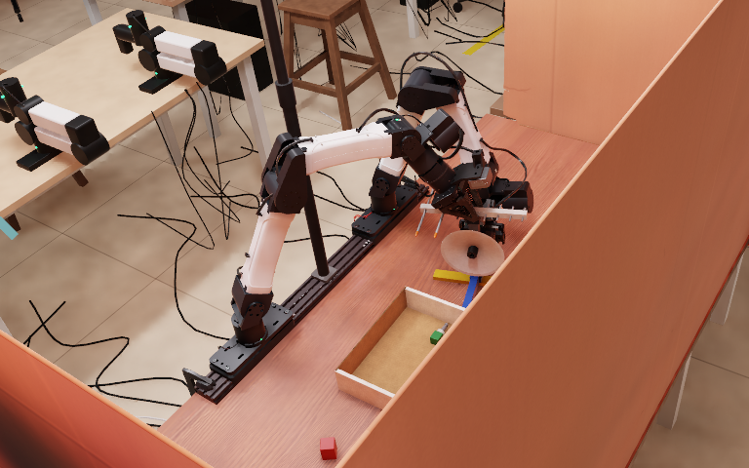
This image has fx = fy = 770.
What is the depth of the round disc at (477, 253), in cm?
168.4
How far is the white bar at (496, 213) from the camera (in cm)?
160.2
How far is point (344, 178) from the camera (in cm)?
340.2
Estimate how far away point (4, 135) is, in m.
2.530
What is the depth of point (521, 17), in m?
2.022
